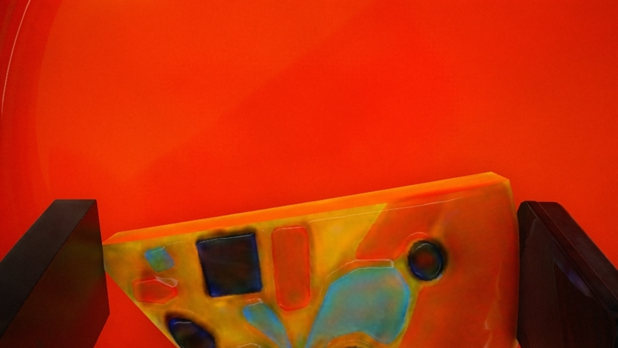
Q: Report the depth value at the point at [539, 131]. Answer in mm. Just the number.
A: 158
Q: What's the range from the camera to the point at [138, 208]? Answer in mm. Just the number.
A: 160
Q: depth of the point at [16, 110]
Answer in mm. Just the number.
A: 157
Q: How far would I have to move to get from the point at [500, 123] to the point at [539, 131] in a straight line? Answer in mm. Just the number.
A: 9
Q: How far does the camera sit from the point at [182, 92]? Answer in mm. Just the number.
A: 157
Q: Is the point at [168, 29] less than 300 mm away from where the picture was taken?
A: yes
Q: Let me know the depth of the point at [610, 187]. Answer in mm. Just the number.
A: 160
